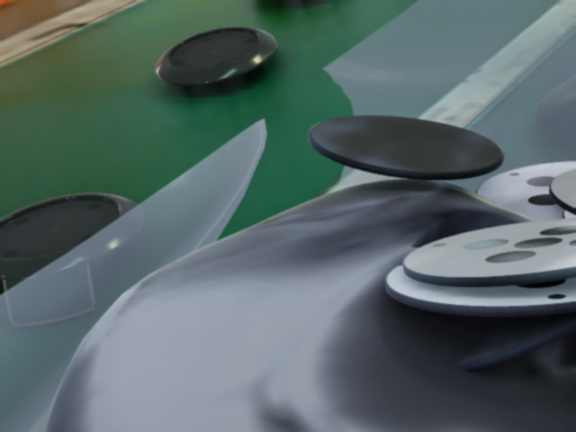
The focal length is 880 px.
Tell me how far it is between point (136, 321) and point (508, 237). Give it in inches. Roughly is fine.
4

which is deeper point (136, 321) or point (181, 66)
point (181, 66)

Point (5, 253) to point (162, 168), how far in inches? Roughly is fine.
5

